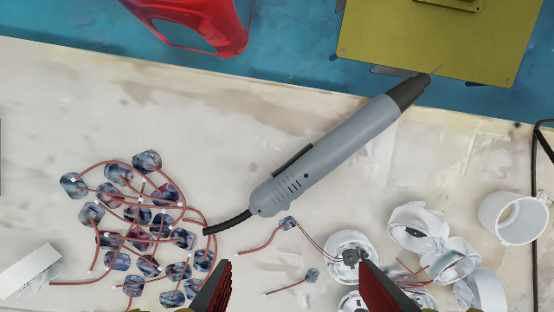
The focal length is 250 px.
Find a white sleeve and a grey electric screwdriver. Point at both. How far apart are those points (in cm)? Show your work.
White sleeve: at (489, 210), depth ≈ 26.3 cm
Grey electric screwdriver: at (352, 135), depth ≈ 22.8 cm
Difference in the image plane ≈ 17.4 cm
Depth difference = 26.3 - 22.8 = 3.5 cm
Straight-line distance = √(difference in the image plane² + depth difference²) = √(17.4² + 3.5²) = 17.7 cm
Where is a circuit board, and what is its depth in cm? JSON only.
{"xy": [144, 160], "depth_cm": 25.9}
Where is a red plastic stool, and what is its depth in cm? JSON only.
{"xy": [217, 13], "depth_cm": 60.5}
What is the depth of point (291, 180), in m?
0.237
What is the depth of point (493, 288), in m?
0.253
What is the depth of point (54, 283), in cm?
29.1
